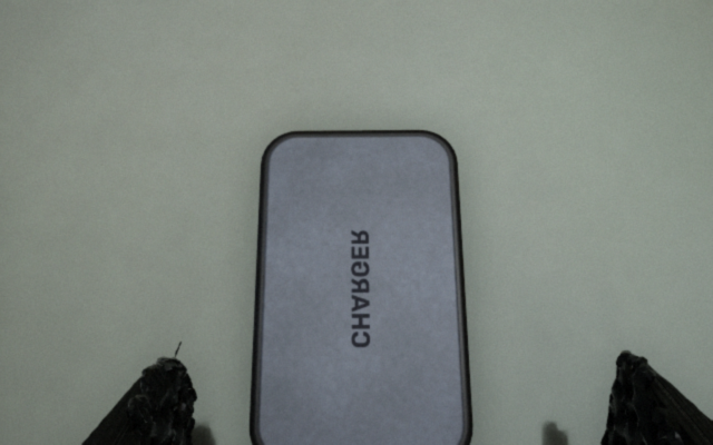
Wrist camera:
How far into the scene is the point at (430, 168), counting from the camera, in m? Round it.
0.14 metres.
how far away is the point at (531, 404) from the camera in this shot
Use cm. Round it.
I'd say 15 centimetres.
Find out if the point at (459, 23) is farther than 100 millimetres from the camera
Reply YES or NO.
YES
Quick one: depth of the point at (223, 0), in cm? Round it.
19 centimetres.
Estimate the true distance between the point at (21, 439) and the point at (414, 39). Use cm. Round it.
My estimate is 14 centimetres.
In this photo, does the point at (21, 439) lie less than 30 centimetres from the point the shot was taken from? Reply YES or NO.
YES
